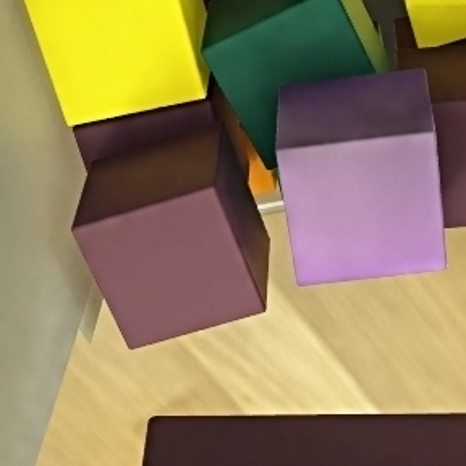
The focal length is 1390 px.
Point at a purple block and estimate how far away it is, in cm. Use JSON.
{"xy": [337, 183], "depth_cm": 22.0}
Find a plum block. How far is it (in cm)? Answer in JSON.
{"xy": [144, 241], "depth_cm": 22.7}
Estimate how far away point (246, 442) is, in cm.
9.5
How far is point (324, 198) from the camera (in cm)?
22.2
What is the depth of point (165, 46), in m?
0.234
